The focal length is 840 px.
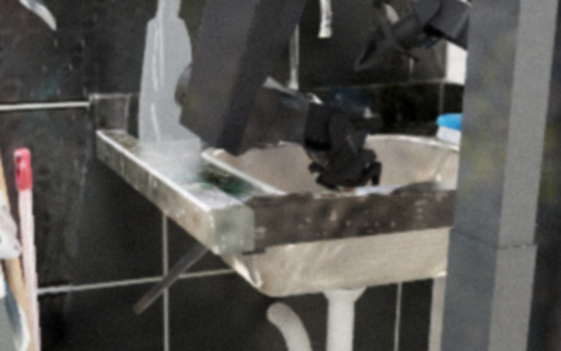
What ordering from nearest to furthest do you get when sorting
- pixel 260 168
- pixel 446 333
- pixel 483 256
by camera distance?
pixel 483 256
pixel 446 333
pixel 260 168

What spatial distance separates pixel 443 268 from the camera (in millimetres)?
1377

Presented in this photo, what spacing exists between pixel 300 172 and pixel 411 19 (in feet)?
1.06

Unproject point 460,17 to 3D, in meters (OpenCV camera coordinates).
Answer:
(0.285, -0.252, 1.401)

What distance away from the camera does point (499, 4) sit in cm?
80.1

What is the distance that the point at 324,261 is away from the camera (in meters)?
1.22

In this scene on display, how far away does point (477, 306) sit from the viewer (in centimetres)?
85.2

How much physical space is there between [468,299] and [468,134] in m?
0.16

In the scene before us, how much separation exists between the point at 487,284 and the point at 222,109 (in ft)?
1.20

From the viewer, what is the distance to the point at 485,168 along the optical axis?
83.2cm

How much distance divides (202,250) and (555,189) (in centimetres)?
50.0

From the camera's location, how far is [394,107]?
1703mm

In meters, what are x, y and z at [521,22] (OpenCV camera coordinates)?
(0.211, -0.135, 0.780)

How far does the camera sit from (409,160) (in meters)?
1.59

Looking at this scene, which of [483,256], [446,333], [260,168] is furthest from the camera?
[260,168]

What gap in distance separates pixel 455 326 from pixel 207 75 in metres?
0.40

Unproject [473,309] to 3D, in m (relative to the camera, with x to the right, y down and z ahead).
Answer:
(0.191, 0.134, 0.857)

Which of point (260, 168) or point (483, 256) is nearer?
point (483, 256)

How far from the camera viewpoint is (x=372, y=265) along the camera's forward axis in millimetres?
1279

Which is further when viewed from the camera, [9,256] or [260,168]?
[260,168]

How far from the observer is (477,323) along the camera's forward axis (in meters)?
0.85

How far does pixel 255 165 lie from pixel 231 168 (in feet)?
0.73
